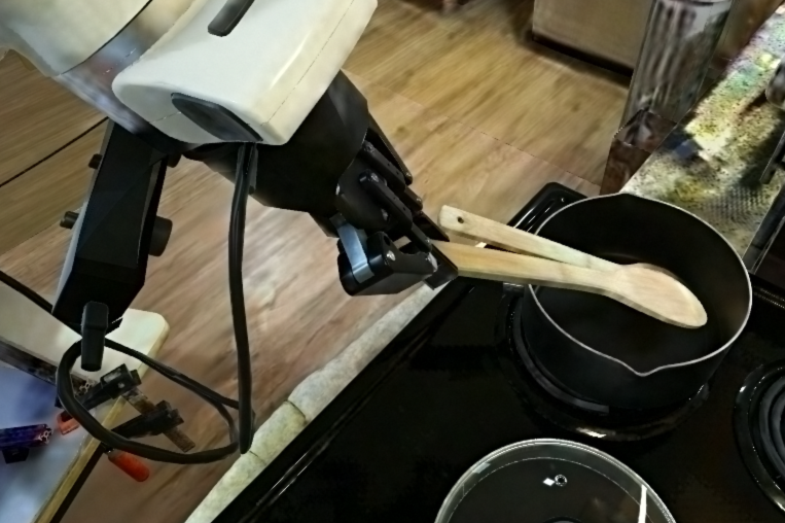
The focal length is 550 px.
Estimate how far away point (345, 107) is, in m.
0.249
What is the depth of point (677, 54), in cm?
171.2
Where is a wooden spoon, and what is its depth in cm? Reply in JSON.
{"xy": [621, 286], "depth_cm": 42.6}
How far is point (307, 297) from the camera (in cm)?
176.4
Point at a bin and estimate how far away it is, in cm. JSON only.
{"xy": [689, 39], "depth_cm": 166.9}
